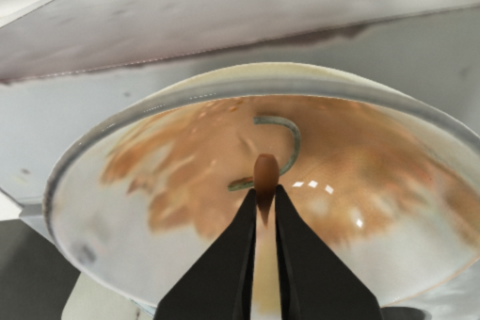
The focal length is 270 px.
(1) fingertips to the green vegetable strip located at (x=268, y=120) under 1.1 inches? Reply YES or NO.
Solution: NO.
